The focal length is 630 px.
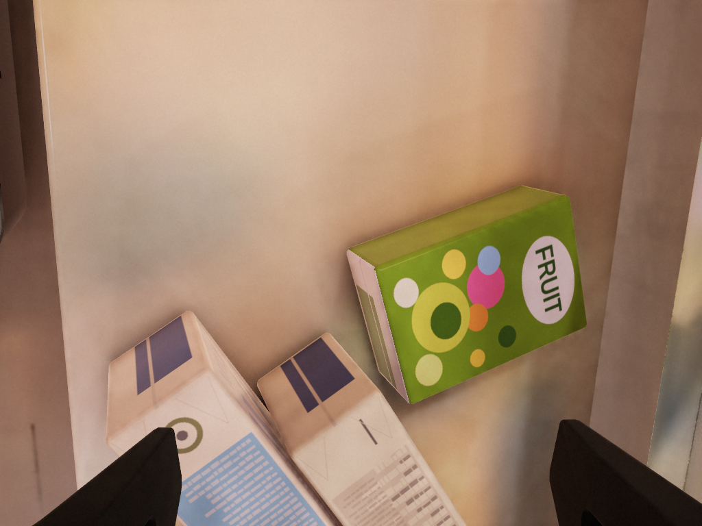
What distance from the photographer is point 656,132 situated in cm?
29.2

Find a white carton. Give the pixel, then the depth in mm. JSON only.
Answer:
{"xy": [308, 396], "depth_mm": 241}

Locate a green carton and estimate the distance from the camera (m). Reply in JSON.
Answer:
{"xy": [522, 242], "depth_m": 0.260}

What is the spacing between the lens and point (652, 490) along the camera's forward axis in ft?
0.264

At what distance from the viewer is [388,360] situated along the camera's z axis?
268mm

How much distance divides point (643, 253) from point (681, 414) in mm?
121

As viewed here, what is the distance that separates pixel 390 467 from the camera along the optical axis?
0.758 feet

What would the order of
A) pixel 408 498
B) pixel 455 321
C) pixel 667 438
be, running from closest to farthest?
1. pixel 667 438
2. pixel 408 498
3. pixel 455 321

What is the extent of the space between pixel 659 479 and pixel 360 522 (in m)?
0.168

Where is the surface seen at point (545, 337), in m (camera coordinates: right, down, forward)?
(0.086, 0.033, 0.276)

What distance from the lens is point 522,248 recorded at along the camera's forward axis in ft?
0.854

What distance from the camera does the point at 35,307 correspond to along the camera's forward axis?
3.173ft

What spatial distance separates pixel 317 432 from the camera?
0.719 feet

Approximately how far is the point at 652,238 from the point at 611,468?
0.241 m

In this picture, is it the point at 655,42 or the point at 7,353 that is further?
the point at 7,353

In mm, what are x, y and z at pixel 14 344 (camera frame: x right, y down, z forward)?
(-523, 127, 970)

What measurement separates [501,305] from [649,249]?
91 mm

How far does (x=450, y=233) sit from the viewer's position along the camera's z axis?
0.255 m

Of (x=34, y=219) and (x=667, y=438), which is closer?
(x=667, y=438)
